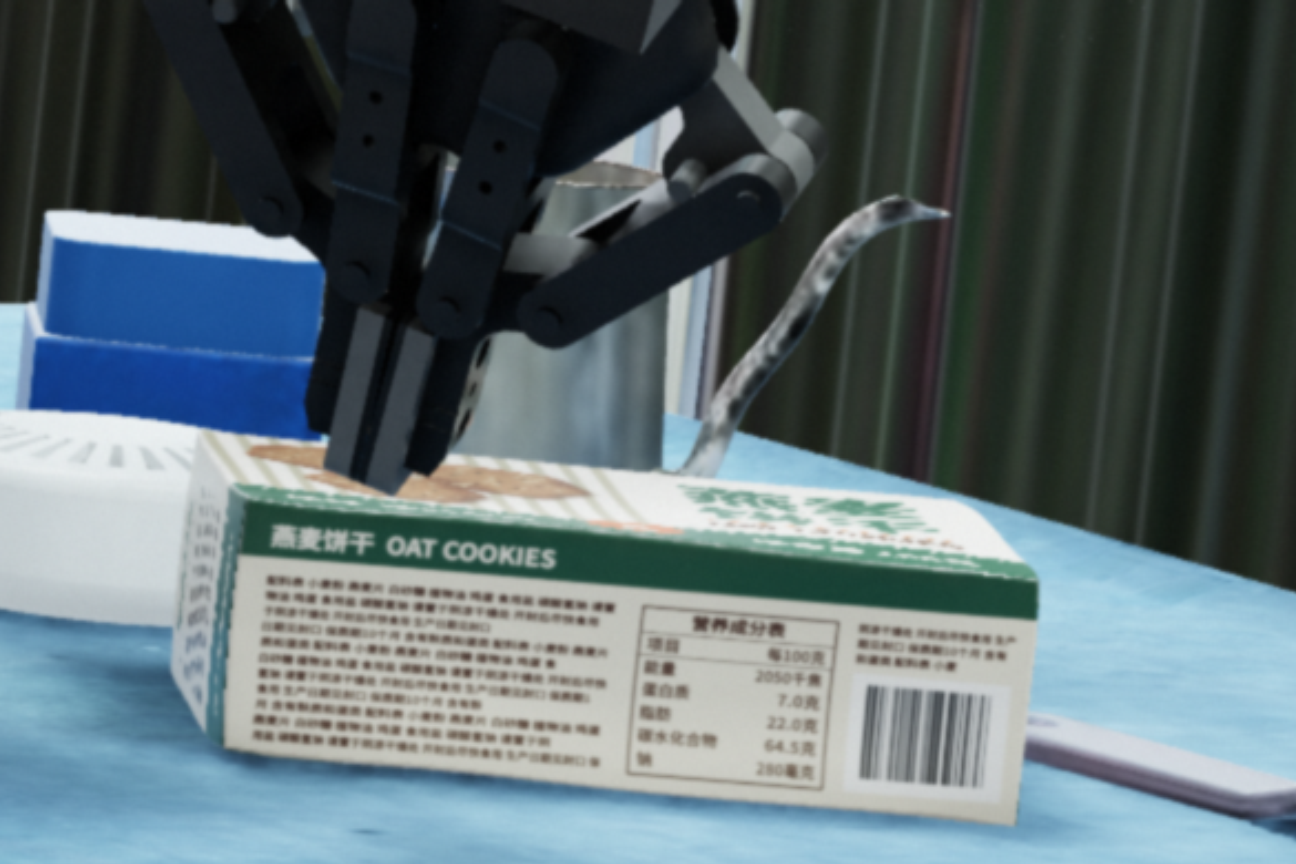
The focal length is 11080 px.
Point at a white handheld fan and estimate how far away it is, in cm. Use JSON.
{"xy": [27, 506], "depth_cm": 216.8}
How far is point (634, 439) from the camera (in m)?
2.391
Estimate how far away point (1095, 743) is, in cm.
211.5
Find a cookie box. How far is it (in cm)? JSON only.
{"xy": [532, 581], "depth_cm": 202.2}
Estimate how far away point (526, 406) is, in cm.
237.6
